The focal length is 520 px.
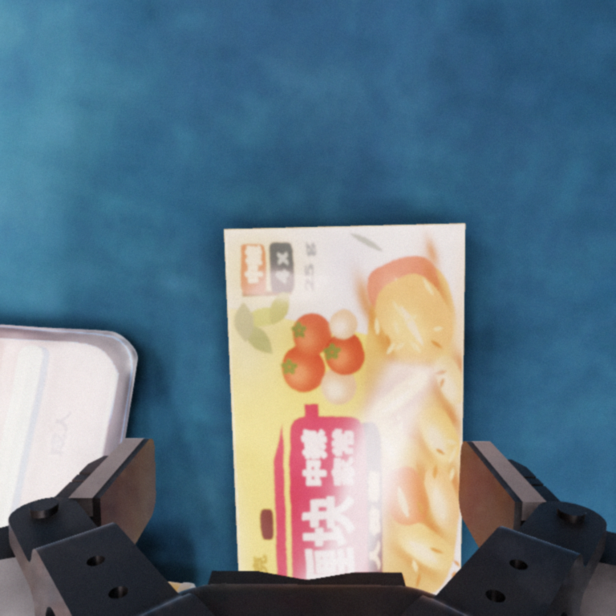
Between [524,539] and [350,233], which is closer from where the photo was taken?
[524,539]

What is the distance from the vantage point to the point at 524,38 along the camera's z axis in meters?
0.171

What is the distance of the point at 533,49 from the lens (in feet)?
0.564

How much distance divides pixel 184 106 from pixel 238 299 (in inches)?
2.80

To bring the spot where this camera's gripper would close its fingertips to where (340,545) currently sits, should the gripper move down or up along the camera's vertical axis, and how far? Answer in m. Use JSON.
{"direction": "down", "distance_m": 0.032}

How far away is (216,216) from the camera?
0.592 ft

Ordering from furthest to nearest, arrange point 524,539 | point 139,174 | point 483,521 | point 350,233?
point 139,174
point 350,233
point 483,521
point 524,539

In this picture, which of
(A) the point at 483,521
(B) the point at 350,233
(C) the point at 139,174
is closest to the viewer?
(A) the point at 483,521

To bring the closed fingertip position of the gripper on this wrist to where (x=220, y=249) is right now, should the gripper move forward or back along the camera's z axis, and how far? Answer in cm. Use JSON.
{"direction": "forward", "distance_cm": 3.2}

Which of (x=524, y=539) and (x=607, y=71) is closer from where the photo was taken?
(x=524, y=539)

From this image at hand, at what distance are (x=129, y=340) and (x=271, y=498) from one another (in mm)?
75

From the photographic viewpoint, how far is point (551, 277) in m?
0.181

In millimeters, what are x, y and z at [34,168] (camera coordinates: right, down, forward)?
(-95, -49, 180)

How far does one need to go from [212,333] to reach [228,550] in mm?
83

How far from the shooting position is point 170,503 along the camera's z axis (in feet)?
0.634

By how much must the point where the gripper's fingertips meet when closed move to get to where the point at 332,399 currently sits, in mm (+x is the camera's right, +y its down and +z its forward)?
(8, -17, 13)

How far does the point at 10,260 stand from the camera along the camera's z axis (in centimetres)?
18.4

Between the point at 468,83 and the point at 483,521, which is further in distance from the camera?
the point at 468,83

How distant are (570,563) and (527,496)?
0.110 feet

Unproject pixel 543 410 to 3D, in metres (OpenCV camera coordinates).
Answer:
(0.085, 0.037, 0.186)

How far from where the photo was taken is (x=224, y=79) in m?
0.175

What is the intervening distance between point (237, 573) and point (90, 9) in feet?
0.589

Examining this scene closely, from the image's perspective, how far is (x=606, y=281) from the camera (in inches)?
7.11

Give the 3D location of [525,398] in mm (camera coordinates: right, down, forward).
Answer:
(78, 32, 186)

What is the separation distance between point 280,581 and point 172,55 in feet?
0.536

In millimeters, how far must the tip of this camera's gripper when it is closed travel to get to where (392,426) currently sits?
31

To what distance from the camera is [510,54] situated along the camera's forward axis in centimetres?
17.2
